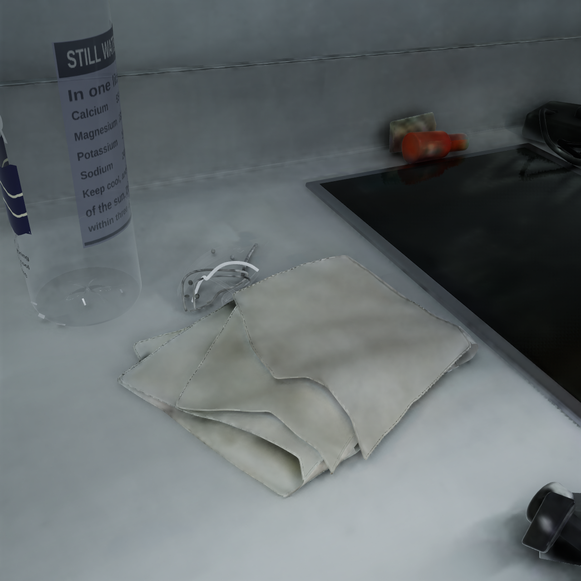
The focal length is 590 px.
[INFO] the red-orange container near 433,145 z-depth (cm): 62.0
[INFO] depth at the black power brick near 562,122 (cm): 68.7
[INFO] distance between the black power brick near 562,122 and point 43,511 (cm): 66.3
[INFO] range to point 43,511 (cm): 28.3
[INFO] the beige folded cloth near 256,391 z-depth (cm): 33.0
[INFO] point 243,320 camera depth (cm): 37.7
